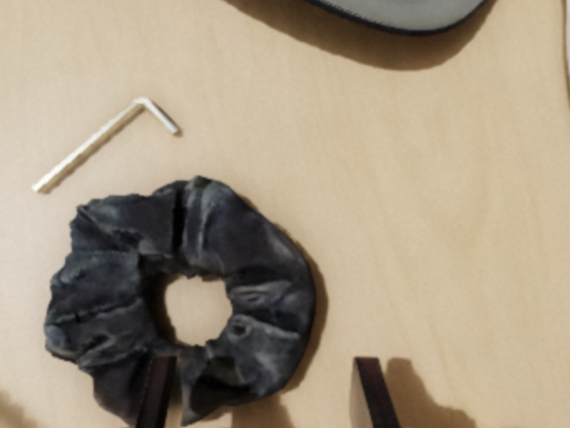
lens-to-hex key seen at (37,188) distance: 200 mm.
true distance the dark scrunchie seen at (181,219) to the hex key seen at (37,188): 62 mm.
measured distance pixel (249,338) to pixel (432,7): 142 mm.
front-most of pixel (331,52), the dark scrunchie seen at (181,219): The dark scrunchie seen at (181,219).
camera depth of pixel (432,7): 207 mm.
camera depth of pixel (249,338): 181 mm.
camera range to pixel (363,254): 210 mm.
pixel (420,49) → pixel (552,420) length: 157 mm.
